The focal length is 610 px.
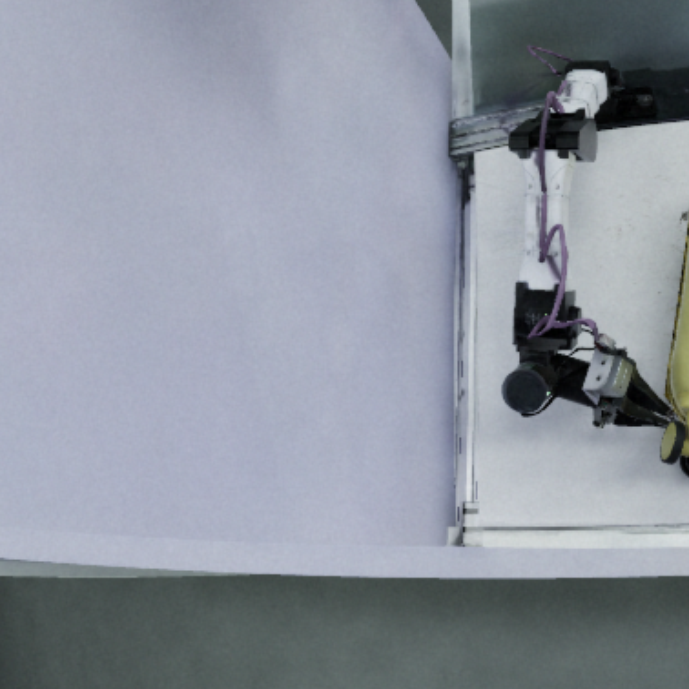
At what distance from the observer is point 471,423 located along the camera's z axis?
38.86 inches

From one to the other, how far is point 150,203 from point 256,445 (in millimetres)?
242

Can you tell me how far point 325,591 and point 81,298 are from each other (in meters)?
1.662

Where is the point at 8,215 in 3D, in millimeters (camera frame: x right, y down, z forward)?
(-228, -93, 367)

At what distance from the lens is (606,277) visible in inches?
36.47

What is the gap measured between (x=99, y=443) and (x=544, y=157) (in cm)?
57.9

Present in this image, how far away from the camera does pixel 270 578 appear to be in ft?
6.472

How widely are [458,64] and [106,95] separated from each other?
3.199ft

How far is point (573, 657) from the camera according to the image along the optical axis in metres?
1.404

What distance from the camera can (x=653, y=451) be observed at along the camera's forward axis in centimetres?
80.9

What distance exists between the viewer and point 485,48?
1.204 meters

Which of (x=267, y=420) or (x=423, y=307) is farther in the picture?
(x=423, y=307)

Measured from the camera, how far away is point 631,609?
53.80 inches

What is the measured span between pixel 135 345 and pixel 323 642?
1.653 metres

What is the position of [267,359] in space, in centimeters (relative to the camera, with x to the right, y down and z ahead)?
(-7.7, 1.4, 60.2)

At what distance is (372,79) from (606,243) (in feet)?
1.524

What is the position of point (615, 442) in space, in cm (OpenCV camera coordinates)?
(40.7, 14.0, 84.3)

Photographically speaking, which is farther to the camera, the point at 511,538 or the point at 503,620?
the point at 503,620

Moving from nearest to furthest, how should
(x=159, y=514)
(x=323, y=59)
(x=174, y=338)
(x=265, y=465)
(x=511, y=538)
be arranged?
1. (x=159, y=514)
2. (x=174, y=338)
3. (x=265, y=465)
4. (x=323, y=59)
5. (x=511, y=538)

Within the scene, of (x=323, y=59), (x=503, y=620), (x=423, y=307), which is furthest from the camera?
(x=503, y=620)

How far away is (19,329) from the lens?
367mm

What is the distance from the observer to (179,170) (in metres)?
0.521

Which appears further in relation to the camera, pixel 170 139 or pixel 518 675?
pixel 518 675
